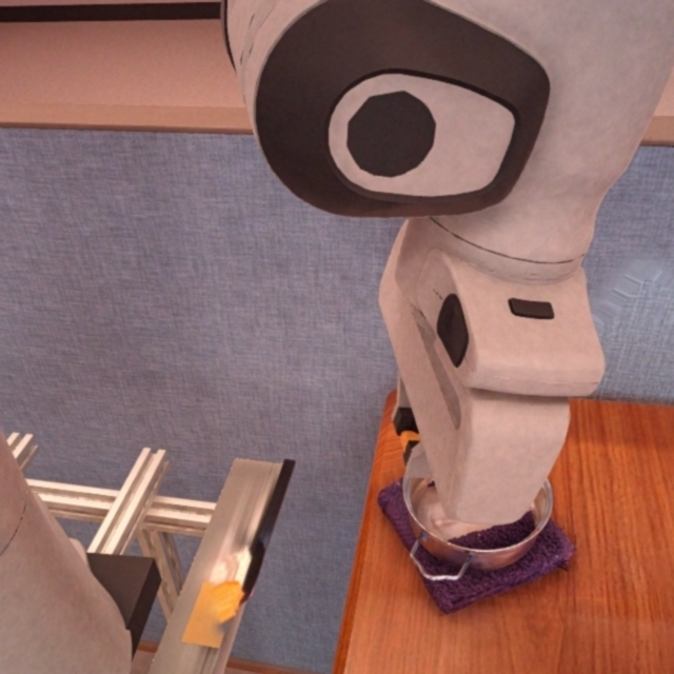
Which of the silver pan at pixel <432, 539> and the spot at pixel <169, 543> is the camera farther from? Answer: The spot at pixel <169, 543>
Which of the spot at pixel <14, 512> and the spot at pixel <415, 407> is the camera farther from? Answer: The spot at pixel <415, 407>
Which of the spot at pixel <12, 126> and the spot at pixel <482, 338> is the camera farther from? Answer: The spot at pixel <12, 126>
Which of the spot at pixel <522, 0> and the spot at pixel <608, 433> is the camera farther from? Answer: The spot at pixel <608, 433>
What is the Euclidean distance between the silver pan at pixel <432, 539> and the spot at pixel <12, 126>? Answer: Around 47.0 centimeters
